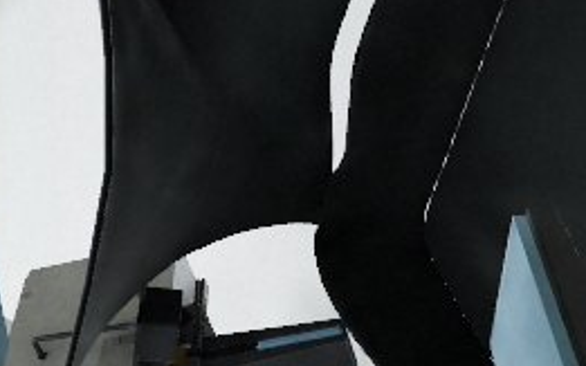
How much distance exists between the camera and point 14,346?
0.467 m

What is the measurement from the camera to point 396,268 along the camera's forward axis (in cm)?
49.0

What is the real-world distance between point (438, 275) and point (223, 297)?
27.7 cm

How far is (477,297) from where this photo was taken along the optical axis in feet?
1.555

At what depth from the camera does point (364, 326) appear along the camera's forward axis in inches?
17.59

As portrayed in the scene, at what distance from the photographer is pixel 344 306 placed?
449 millimetres

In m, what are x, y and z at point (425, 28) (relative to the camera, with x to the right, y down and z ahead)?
(0.058, -0.068, 0.436)

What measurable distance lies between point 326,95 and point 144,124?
129 millimetres

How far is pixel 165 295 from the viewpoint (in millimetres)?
425

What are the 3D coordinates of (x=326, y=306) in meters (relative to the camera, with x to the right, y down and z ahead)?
(0.020, 0.075, 0.605)

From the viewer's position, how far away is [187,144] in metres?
0.367

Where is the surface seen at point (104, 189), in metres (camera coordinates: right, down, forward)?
(-0.056, 0.002, 0.294)

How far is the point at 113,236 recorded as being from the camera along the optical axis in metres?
0.339

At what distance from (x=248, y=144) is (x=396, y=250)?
4.65 inches

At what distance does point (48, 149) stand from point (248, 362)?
2.718 feet

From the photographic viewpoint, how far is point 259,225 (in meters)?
0.464

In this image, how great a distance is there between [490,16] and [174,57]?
0.573ft
